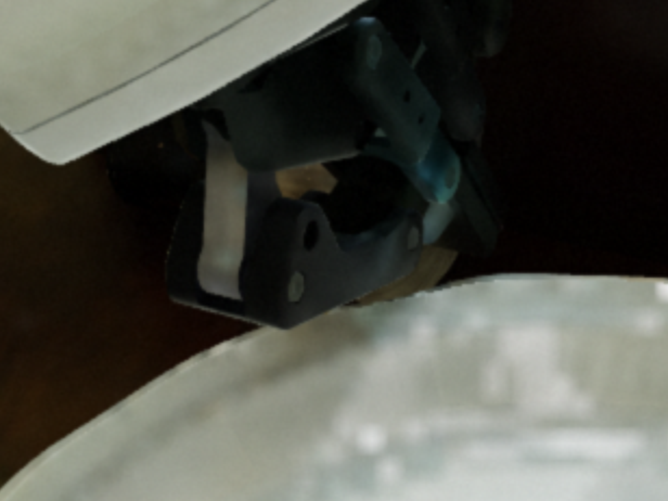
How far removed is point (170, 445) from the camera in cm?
27.4

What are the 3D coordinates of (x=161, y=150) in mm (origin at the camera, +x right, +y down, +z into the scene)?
(-49, -28, 374)

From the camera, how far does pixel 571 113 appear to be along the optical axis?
1.138ft

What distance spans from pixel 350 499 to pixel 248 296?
0.059m

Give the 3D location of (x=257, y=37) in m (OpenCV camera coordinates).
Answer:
(-0.008, -0.021, 0.134)

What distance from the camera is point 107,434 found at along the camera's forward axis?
0.275 metres

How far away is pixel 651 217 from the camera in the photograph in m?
0.357

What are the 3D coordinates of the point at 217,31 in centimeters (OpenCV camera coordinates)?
(-1.2, -2.2, 13.1)

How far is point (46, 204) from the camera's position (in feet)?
1.341

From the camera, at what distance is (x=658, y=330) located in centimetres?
28.5

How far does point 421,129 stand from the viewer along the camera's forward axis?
0.269 meters

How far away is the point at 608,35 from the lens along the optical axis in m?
0.328

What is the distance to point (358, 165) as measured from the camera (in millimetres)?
296

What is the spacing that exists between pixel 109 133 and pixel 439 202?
0.535ft

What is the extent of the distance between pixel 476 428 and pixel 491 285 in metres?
0.033
